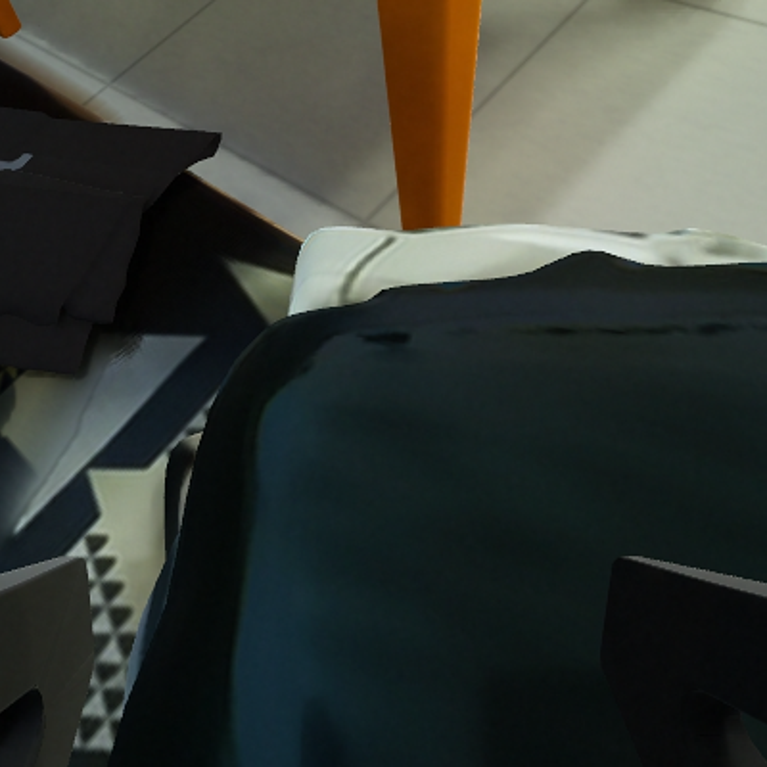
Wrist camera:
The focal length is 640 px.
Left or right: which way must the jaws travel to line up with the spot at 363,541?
right

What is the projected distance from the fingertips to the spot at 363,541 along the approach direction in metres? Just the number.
0.107

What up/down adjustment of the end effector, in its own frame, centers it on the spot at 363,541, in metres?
0.049 down

